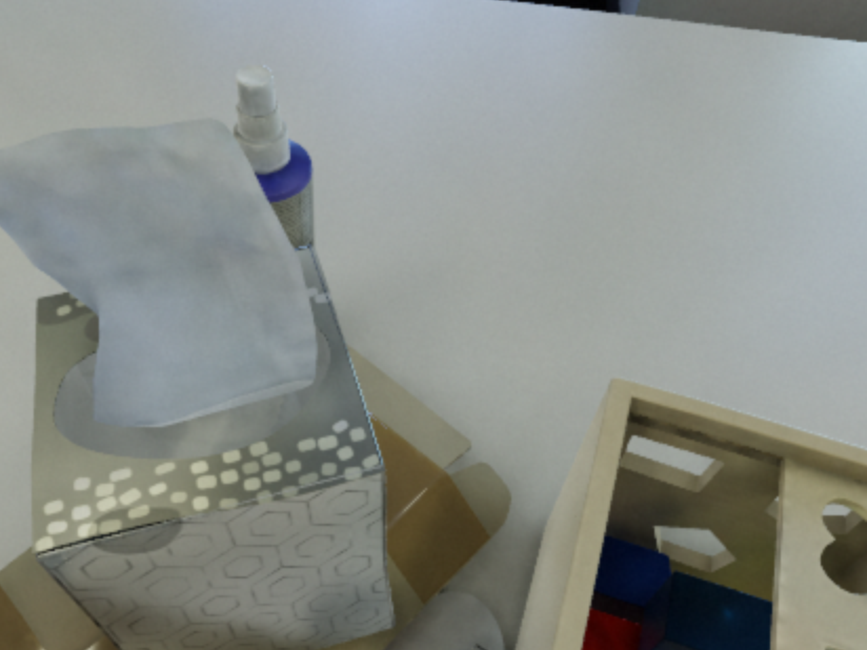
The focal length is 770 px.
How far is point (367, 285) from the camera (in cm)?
54.1
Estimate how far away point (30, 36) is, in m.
0.72
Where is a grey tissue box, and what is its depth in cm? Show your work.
Pixel: (205, 585)
Endpoints: (31, 508), (376, 442)
Size in pixels = sqrt((376 - 31)^2 + (508 - 442)^2) = 351 px
Physical size: about 10.9 cm
Distance = focal length * physical size / size in pixels = 770 * 10.9 / 351 = 23.9 cm
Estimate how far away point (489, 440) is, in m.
0.47
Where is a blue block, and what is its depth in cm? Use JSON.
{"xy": [699, 615], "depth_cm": 32.2}
